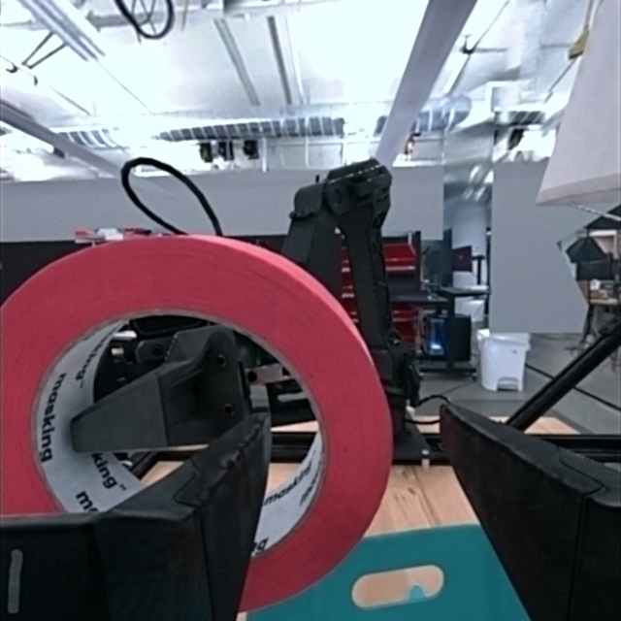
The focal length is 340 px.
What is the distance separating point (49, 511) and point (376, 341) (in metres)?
0.42

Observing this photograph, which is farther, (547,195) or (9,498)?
(547,195)

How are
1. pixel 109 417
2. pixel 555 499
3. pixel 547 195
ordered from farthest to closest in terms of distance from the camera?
pixel 547 195, pixel 109 417, pixel 555 499

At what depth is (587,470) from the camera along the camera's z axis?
0.06 m

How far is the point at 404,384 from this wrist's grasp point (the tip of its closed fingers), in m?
0.41

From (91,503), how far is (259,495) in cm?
6.2

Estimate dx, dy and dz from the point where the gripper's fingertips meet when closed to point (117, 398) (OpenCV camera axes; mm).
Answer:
(-80, -5, 14)

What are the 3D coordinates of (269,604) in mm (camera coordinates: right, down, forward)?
(-13, 92, 107)

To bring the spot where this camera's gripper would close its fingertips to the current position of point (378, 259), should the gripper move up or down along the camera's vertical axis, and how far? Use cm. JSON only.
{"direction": "up", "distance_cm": 10.5}

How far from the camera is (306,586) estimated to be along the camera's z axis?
0.10m

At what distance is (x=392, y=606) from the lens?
0.677ft

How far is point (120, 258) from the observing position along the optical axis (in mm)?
84

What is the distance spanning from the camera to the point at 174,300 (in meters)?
0.09

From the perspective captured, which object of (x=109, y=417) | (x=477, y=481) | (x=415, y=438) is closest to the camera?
(x=477, y=481)

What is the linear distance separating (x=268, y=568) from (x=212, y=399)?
0.268 feet

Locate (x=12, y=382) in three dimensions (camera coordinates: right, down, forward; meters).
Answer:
(-0.080, 0.019, 0.092)

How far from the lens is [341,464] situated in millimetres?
96

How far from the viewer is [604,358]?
48.1 cm

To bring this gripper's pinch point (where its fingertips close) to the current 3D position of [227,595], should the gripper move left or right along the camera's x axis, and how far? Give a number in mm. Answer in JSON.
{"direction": "left", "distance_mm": 29}

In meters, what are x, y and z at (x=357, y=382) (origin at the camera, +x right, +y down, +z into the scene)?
(0.012, 0.019, 0.090)

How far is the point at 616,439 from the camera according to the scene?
544mm

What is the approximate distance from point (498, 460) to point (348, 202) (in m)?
0.35

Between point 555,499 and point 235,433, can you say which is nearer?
point 555,499

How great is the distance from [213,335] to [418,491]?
408 mm

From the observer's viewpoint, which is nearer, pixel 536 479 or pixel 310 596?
pixel 536 479

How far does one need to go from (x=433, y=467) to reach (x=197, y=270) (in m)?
0.53

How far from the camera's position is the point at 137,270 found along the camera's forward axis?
0.277 feet
